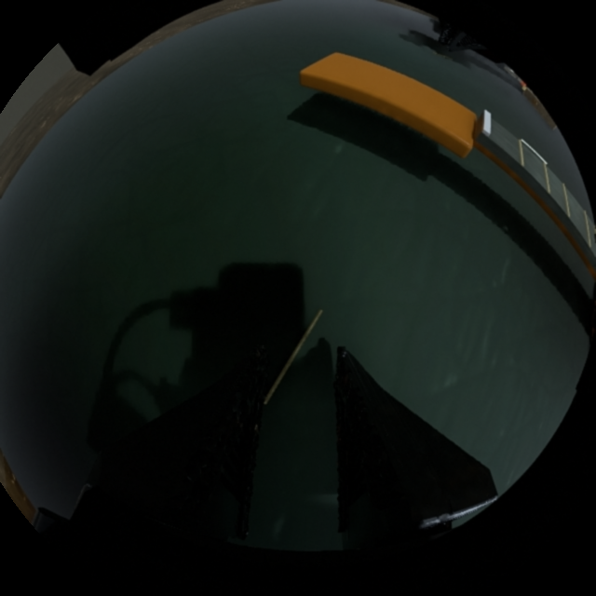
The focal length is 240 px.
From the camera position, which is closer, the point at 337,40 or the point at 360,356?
the point at 360,356

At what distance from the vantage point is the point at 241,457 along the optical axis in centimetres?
7.2

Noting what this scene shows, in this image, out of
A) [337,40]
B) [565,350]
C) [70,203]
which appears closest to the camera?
[565,350]

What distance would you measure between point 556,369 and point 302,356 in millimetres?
216

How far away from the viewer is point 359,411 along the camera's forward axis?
0.185 ft

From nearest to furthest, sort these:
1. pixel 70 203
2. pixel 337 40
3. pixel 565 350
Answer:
pixel 565 350
pixel 70 203
pixel 337 40

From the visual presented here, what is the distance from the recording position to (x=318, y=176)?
0.464 ft

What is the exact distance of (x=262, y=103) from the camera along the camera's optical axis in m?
0.16

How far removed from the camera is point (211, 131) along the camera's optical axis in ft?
0.50

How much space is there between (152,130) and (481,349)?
1.043ft

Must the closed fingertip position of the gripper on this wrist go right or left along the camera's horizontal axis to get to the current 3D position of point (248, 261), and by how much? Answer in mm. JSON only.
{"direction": "left", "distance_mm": 29}

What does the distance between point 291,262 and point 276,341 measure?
1.69 inches

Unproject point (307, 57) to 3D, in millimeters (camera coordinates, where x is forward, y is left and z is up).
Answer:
(185, -12, 286)

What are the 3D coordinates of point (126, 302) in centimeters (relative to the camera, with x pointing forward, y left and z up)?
(12.6, 10.9, -0.3)

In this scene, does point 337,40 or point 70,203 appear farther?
point 337,40

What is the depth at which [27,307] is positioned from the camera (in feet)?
0.41

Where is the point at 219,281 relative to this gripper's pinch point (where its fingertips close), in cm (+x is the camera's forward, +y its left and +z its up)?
(2.6, 4.5, 3.5)

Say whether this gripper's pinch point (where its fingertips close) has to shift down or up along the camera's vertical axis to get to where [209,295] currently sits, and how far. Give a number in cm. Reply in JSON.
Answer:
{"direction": "up", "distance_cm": 2.7}

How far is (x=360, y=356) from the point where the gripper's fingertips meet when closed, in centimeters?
3.5

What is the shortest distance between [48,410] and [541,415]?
1.324 feet

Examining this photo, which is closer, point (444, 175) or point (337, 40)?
point (444, 175)

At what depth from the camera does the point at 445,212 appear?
13.6 centimetres

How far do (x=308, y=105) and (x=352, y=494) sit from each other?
9.86 inches

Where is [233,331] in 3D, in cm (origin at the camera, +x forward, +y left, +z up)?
(12.2, 3.4, -1.8)

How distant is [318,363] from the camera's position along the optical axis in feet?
0.39

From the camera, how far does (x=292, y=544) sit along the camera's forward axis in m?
0.09
